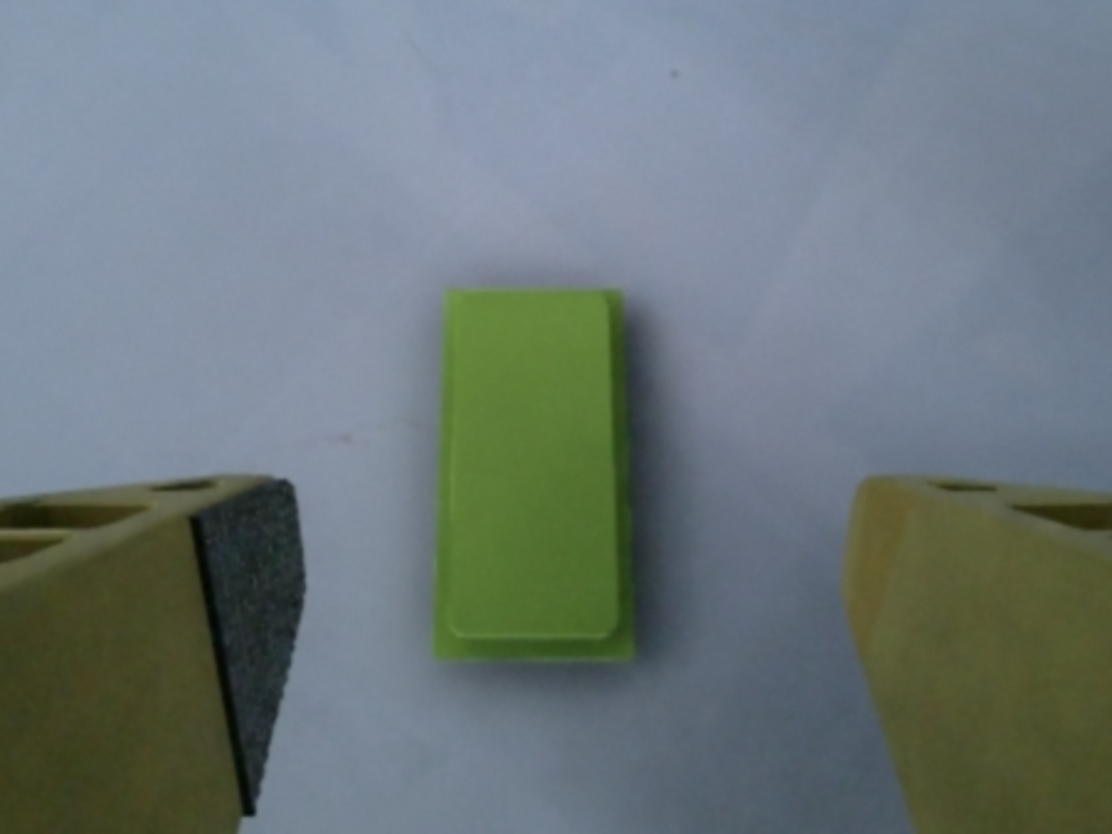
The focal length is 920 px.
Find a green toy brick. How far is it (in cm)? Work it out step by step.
Location: (516, 588)
Edges: (533, 288), (533, 661)
Apparent size = 661 - 288 = 373 px
True size: about 6.2 cm
Depth = focal length * true size / apparent size = 920 * 6.2 / 373 = 15.3 cm
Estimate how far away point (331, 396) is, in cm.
16.9
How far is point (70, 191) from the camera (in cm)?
18.3
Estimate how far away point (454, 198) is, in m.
0.183
